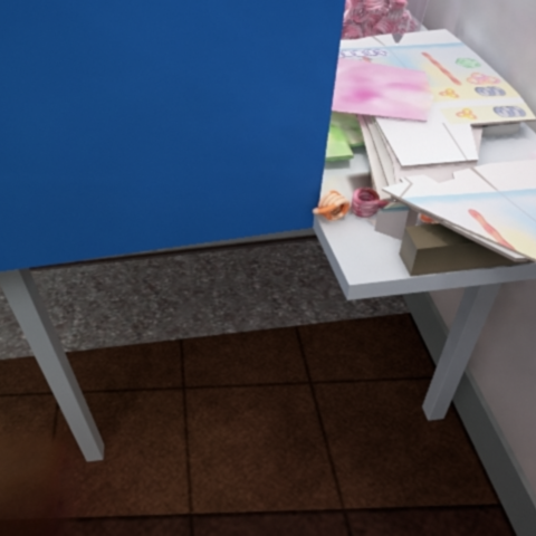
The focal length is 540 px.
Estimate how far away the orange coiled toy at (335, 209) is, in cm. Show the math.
Real size ≈ 3.8 cm
Edges: (320, 199), (344, 215)
Apparent size = √((344 − 320)² + (215 − 199)²) = 29 px
Distance from the camera = focal length × real size / apparent size = 540 × 3.8 / 29 = 70.8 cm
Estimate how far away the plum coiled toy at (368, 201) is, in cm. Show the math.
Real size ≈ 3.9 cm
Edges: (357, 216), (376, 191)
Apparent size = √((376 − 357)² + (216 − 191)²) = 31 px
Distance from the camera = focal length × real size / apparent size = 540 × 3.9 / 31 = 67.9 cm
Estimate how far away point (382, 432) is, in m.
1.165
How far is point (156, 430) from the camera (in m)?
1.203
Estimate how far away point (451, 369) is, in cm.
104.6
